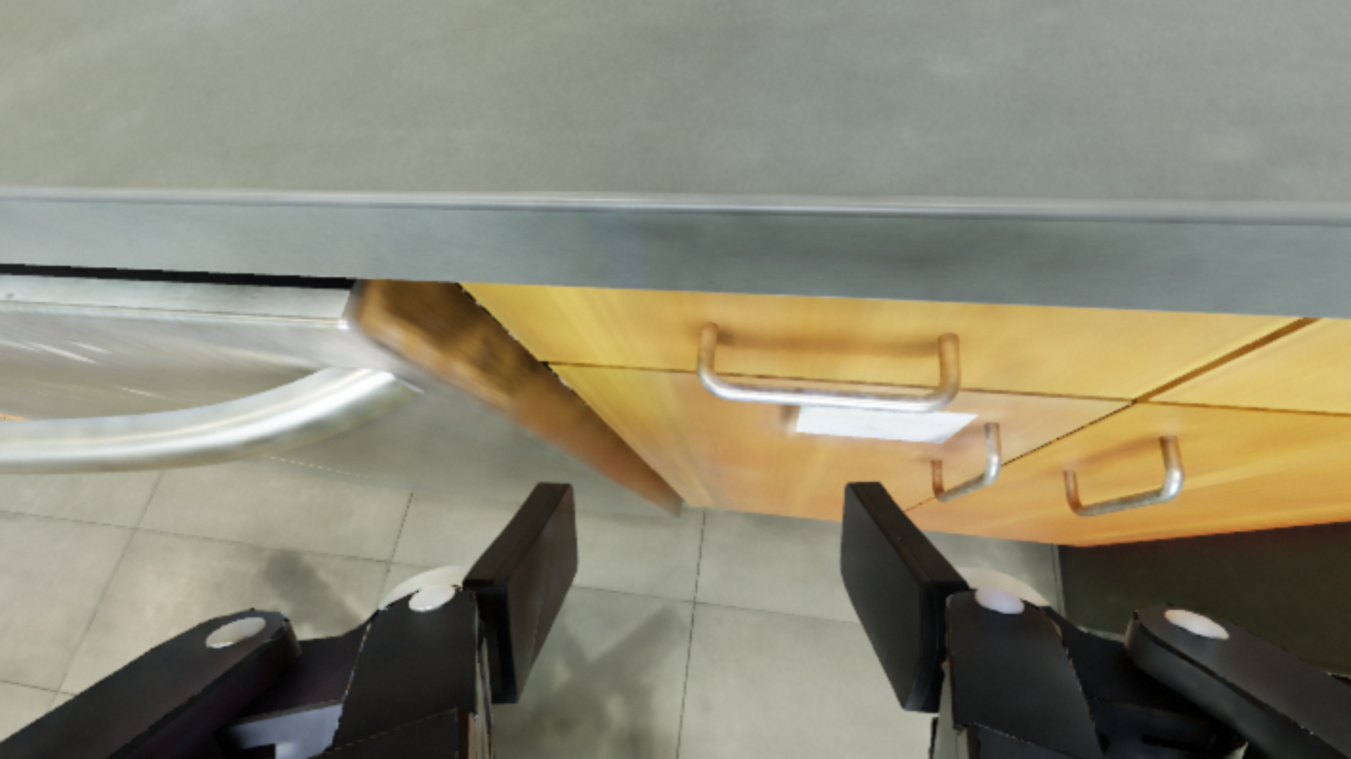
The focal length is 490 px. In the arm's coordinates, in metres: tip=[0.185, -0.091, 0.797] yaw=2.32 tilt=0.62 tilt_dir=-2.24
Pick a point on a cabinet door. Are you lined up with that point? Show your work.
Cabinet door: pixel (1315, 467)
Where the gripper would land if lowered vertically: (756, 569)
Offset right in the picture ≈ 0.339 m
Offset up in the picture ≈ 0.046 m
Picture right, in the arm's axes = (cos(yaw), sin(yaw)) = (cos(2.32), sin(2.32)) = (-0.681, 0.732)
Picture up, in the arm's axes = (-sin(yaw), cos(yaw)) = (-0.732, -0.681)
Move = offset right × picture right + offset up × picture up = 0.339 × (-0.681, 0.732) + 0.046 × (-0.732, -0.681) = (-0.265, 0.217) m
Goal = tip + move = (0.185, -0.091) + (-0.265, 0.217) = (-0.080, 0.126) m
Length of the move = √((-0.265)² + 0.217²) = 0.343 m
Lined up (within 0.02 m)? 0.343 ≥ 0.02, so no
